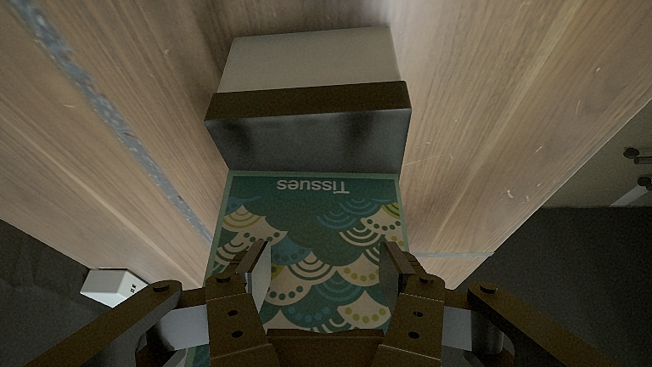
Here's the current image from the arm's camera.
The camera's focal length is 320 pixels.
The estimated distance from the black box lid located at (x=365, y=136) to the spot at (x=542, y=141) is 0.228 m.
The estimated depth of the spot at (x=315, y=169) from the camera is 0.207 m.
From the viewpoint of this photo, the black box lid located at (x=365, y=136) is 0.181 m away.
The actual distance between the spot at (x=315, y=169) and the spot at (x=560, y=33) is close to 0.194 m.
